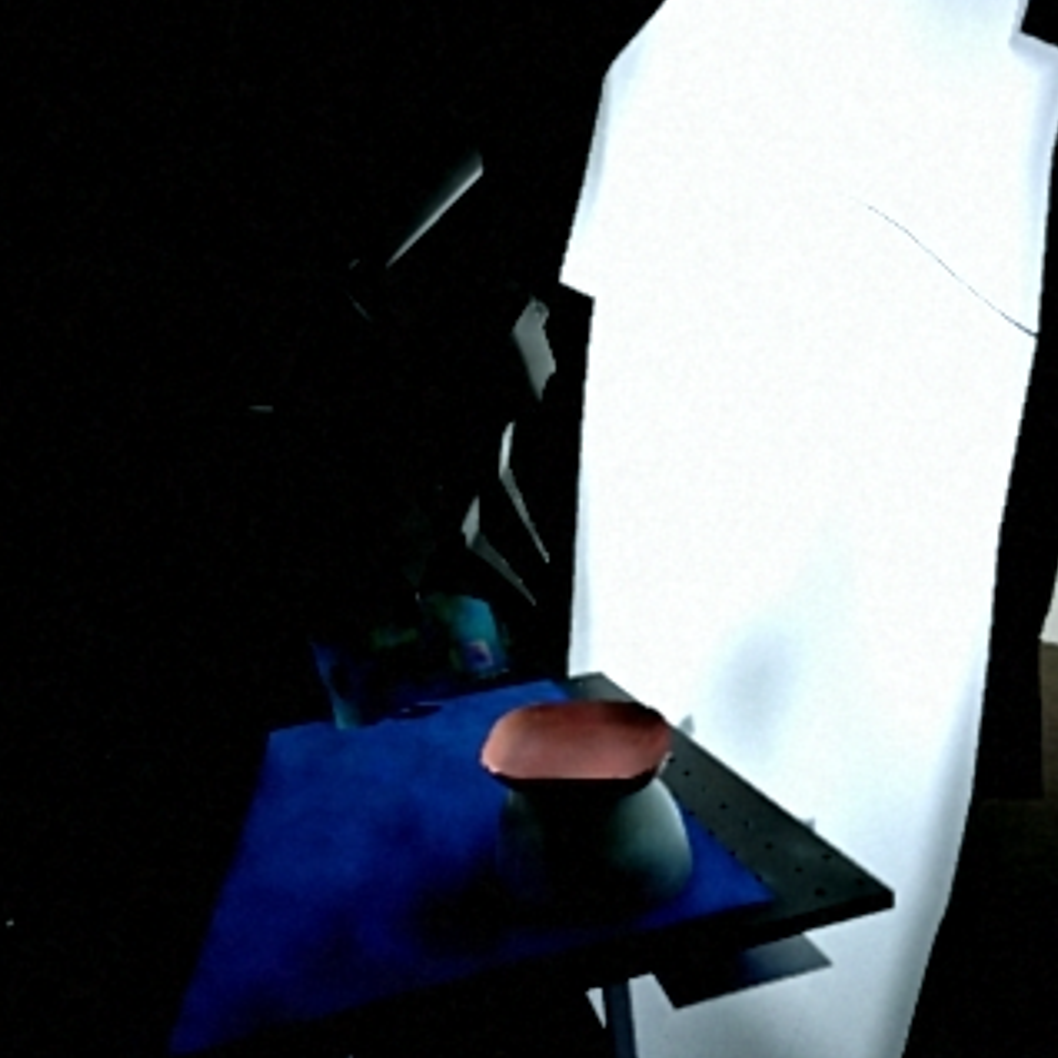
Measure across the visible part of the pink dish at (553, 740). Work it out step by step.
Physical span ≈ 13.5 cm
Opposite edges: (483, 748), (668, 748)
Apparent span = 668 - 483 = 185 px
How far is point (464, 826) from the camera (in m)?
0.551
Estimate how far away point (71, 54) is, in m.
0.221
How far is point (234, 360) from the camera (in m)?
0.255
